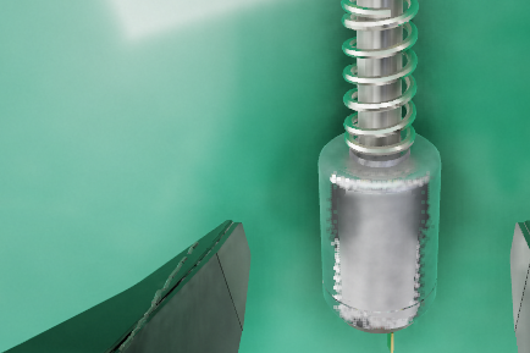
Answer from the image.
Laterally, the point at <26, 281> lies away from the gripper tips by 7.2 cm left.
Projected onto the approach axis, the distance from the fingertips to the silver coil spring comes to 1.6 cm.
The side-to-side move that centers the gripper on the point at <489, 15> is 1.8 cm right.
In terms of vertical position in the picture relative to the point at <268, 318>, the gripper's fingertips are further up.
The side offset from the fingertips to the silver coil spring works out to 0.4 cm left.
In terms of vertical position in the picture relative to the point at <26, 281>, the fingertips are further up.
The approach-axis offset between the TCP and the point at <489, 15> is 2.6 cm.
